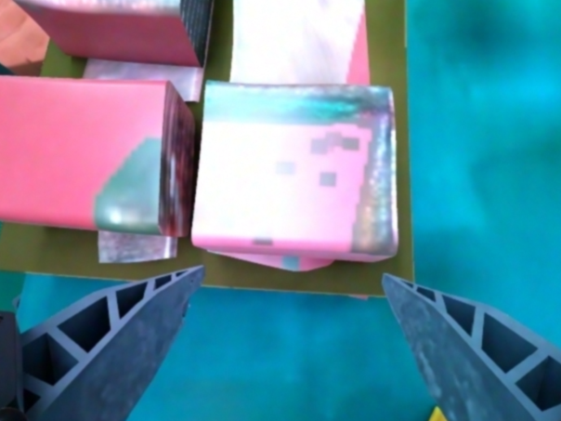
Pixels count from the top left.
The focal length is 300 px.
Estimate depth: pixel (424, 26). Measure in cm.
36.1 cm.

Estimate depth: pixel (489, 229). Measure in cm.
31.8 cm.

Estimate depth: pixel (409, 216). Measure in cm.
25.2 cm.

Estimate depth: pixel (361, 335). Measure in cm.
30.6 cm.

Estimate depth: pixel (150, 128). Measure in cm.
20.0 cm.

